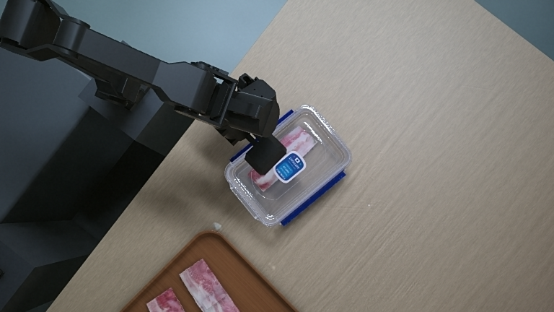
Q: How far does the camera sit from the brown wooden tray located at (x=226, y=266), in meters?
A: 1.25
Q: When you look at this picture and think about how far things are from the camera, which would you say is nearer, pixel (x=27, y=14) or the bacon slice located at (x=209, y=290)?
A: pixel (x=27, y=14)
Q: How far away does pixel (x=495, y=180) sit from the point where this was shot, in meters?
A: 1.28
